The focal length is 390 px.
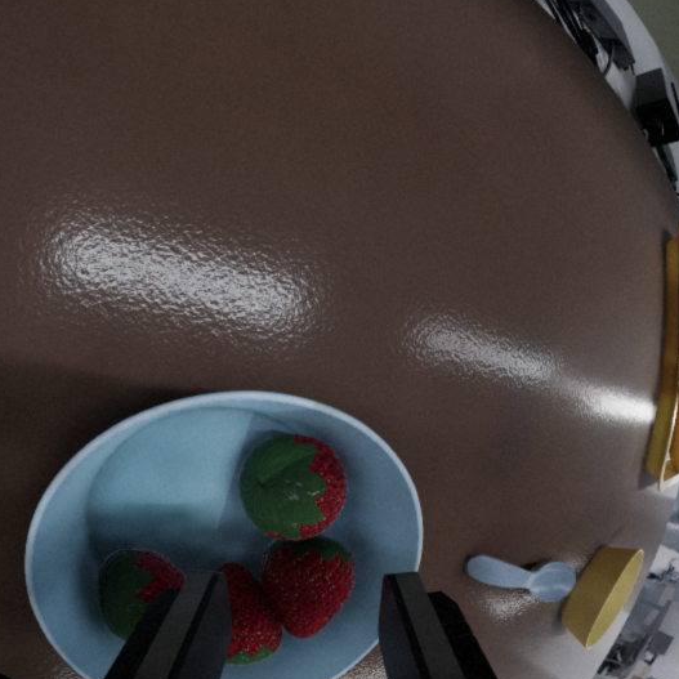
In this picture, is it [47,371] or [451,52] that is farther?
[451,52]

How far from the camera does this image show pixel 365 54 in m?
0.151

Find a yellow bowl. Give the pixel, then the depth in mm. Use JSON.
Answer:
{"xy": [616, 577], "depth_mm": 247}

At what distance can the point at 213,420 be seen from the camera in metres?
0.122

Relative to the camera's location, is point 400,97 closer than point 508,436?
Yes

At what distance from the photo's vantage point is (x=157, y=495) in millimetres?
113

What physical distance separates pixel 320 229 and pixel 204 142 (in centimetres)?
5.5

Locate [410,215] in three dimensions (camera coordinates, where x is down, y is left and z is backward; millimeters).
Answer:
(-55, -32, -163)

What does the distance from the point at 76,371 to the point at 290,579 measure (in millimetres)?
97

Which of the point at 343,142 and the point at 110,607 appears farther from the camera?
the point at 343,142

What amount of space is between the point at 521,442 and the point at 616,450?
0.184 m

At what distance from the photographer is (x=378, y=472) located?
0.115 m

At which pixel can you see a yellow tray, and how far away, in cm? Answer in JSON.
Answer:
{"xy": [659, 456], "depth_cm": 33.2}

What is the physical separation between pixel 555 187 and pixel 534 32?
15.0cm

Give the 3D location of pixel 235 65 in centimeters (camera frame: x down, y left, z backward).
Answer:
(-11.0, 3.9, -12.3)

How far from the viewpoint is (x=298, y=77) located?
13.6 centimetres

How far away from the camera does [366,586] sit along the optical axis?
0.403ft

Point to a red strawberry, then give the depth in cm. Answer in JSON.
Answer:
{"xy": [300, 589], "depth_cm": 10.5}

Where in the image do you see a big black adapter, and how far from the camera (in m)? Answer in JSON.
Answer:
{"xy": [653, 97], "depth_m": 0.326}

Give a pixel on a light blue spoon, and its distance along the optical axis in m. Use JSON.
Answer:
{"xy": [557, 583], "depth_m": 0.241}

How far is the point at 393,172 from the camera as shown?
0.159 m

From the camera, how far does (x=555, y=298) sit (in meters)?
0.221
